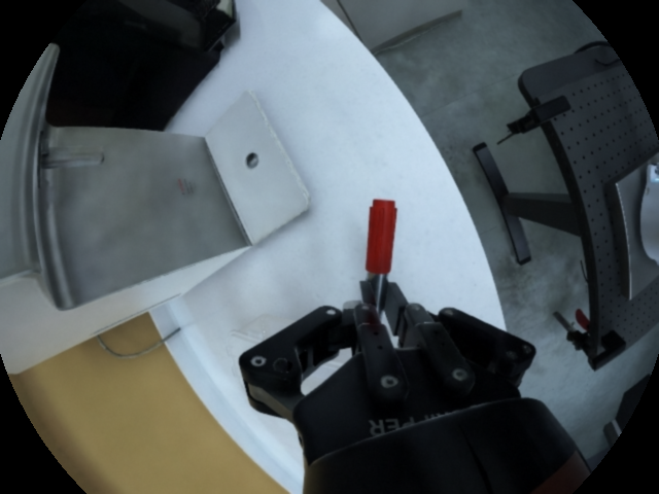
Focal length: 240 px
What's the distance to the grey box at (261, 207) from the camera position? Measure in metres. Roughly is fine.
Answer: 0.27 m
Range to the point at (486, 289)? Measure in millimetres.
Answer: 215 mm
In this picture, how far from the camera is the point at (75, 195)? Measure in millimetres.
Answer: 116 mm
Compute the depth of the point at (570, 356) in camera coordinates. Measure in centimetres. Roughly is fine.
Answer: 77 cm
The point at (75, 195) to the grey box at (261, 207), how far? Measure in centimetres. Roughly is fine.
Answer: 21 cm
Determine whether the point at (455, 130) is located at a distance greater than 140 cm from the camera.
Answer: no
